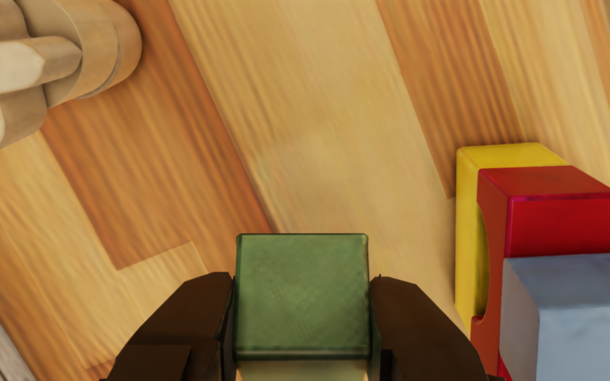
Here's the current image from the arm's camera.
- Where along the depth axis is pixel (550,214), counting from the camera? Roughly is fine.
- 0.17 m.
- the depth at pixel (574,7)? Roughly is fine.
- 0.21 m.
- the camera and pixel (478,363) less than 0.081 m apart?
- No.
